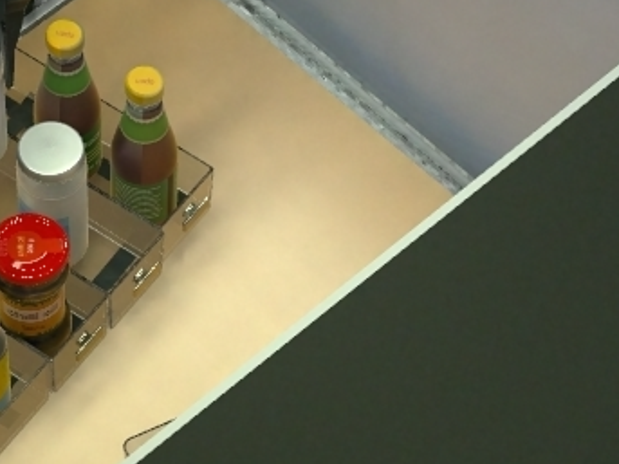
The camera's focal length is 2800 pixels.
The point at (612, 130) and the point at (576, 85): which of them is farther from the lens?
The point at (576, 85)
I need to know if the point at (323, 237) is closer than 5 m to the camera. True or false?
True
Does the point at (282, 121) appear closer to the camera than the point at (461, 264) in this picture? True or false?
False
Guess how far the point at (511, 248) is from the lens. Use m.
1.48 m
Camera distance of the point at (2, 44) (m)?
2.29 m
